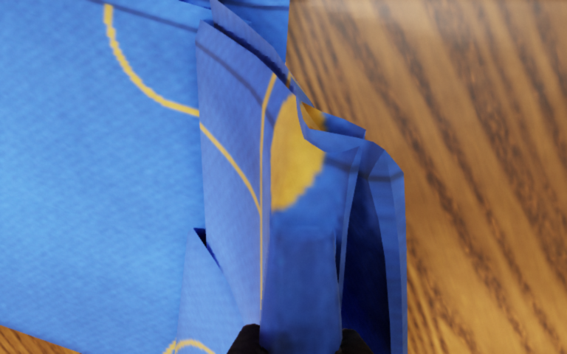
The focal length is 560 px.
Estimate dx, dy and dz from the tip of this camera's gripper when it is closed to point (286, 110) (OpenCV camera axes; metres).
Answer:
(-0.002, -0.042, 0.002)

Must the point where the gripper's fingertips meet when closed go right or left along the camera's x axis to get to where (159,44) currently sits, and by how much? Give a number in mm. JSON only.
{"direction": "left", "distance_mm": 37}

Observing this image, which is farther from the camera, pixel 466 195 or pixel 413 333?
pixel 413 333

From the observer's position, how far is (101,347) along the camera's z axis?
0.23 m

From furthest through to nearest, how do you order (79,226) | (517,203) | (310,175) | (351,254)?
(79,226) > (517,203) > (351,254) > (310,175)

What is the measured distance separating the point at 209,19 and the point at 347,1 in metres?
0.04

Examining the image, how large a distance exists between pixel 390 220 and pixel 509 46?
0.267 feet

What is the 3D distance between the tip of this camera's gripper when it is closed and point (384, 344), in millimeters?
29

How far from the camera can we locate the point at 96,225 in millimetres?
194

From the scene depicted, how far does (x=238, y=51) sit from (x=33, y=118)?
8.6 cm

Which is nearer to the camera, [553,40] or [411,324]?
[553,40]

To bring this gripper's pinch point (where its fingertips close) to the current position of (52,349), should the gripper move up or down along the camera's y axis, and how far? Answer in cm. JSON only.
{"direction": "down", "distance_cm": 4.7}

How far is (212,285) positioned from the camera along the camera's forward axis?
172 millimetres

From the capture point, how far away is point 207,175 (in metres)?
0.17

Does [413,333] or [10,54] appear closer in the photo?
[10,54]

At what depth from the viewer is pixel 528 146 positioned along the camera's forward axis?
159mm

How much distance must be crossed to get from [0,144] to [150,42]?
69 mm

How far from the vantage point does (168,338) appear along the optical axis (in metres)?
0.21

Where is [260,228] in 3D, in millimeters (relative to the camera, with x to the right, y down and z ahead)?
(-5, 11, 121)

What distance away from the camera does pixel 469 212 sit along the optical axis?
0.17m

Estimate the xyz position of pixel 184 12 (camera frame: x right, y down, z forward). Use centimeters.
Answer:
(-2.6, -4.4, 15.0)

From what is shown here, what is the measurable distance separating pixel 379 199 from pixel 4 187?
154mm

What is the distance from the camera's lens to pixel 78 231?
0.20 metres

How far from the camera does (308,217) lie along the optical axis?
89 mm

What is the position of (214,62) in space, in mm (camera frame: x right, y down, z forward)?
(-17, -28, 140)

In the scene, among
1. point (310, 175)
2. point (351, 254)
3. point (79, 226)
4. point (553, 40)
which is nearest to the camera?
point (310, 175)
